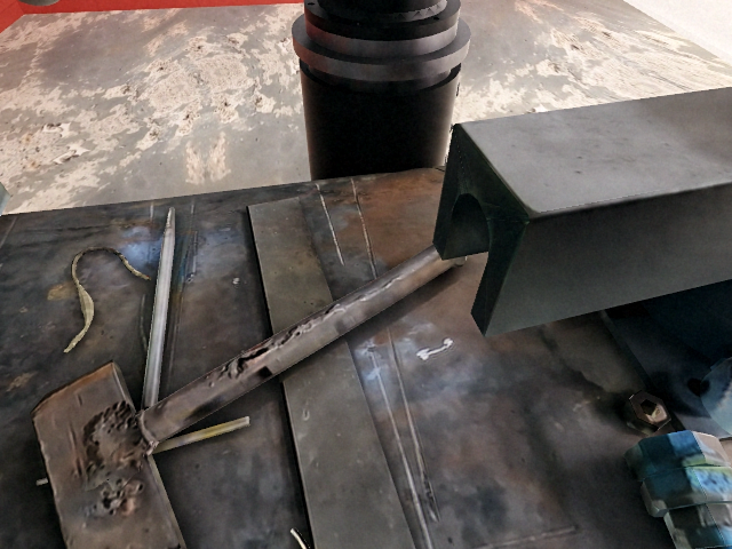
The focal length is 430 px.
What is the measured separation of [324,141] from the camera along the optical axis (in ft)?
1.479

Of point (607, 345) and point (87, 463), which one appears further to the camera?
point (607, 345)

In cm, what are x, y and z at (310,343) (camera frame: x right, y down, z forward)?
(-3.7, 4.7, 28.8)

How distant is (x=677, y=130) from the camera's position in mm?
194

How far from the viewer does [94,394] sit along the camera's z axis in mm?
263

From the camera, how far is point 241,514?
238mm

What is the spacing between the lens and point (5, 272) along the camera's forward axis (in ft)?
1.161

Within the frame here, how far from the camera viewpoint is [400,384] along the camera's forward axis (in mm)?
292

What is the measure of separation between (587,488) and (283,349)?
0.201 meters

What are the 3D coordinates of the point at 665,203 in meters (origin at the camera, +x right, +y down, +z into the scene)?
(0.118, -0.028, 0.168)

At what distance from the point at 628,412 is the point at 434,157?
12.08 inches

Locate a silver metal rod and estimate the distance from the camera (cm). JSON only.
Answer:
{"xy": [149, 384], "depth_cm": 27.9}

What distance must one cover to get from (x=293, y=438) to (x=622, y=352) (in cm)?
24.0

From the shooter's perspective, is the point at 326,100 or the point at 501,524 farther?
the point at 326,100

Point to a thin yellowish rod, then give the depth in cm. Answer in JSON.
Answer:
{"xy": [222, 429], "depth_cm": 26.4}

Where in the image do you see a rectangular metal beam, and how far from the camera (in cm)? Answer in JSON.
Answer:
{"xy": [647, 176], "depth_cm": 17.0}

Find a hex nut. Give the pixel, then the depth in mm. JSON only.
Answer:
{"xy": [652, 421], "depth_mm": 263}

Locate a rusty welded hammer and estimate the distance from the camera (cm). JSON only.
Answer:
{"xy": [105, 429], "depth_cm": 25.0}

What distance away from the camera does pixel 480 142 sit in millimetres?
186

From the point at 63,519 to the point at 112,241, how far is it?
9.12 inches

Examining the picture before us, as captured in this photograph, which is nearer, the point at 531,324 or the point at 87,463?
the point at 531,324

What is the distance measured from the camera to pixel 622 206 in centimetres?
16.2
